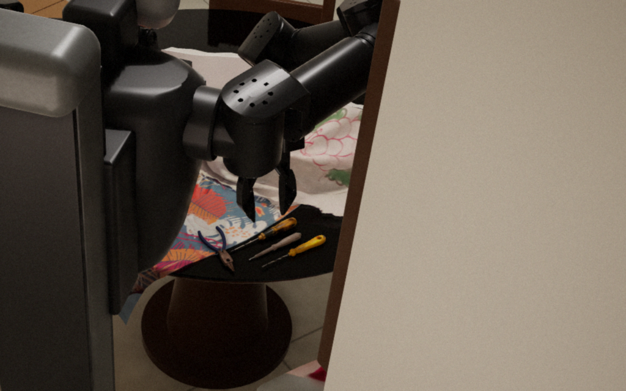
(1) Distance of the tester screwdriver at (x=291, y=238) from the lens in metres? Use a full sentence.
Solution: The tester screwdriver at (x=291, y=238) has a depth from the camera of 1.84 metres.
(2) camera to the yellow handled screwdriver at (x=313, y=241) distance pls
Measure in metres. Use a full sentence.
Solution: Seen from the camera, the yellow handled screwdriver at (x=313, y=241) lies at a depth of 1.84 metres.
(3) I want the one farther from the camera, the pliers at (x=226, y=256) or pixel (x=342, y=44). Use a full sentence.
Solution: In this photo, of the pliers at (x=226, y=256) and pixel (x=342, y=44), the more distant one is the pliers at (x=226, y=256).
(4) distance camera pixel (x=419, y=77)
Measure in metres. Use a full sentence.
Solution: From where the picture was taken, pixel (x=419, y=77) is about 0.83 metres away.
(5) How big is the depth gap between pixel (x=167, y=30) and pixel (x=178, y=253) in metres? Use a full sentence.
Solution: The range offset of pixel (x=167, y=30) beyond pixel (x=178, y=253) is 0.69 metres.
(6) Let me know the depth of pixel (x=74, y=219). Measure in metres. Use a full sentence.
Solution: The depth at pixel (x=74, y=219) is 1.07 metres.
